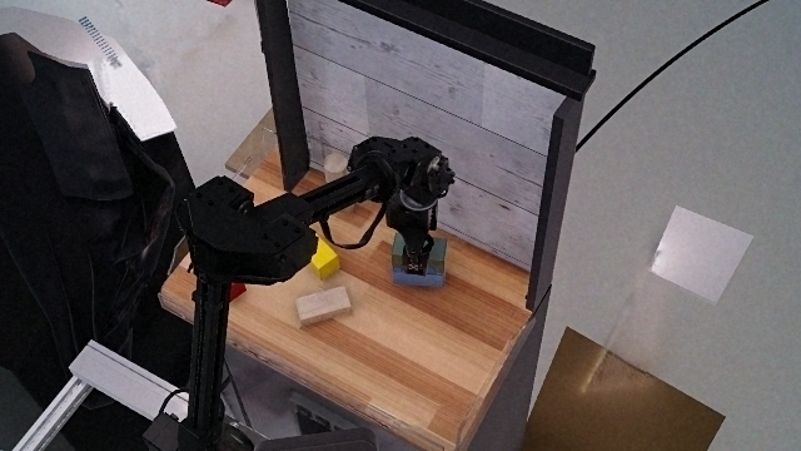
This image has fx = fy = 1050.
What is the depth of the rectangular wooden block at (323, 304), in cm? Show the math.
True size: about 6.0 cm
Edges: (298, 312), (348, 298)
Size in the image = sqrt((348 - 298)^2 + (312 - 298)^2) = 52 px
Distance = focal length * true size / size in the image = 1050 * 6.0 / 52 = 121.2 cm
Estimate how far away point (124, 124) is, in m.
1.414
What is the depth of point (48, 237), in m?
1.293
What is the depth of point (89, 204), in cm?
132.6
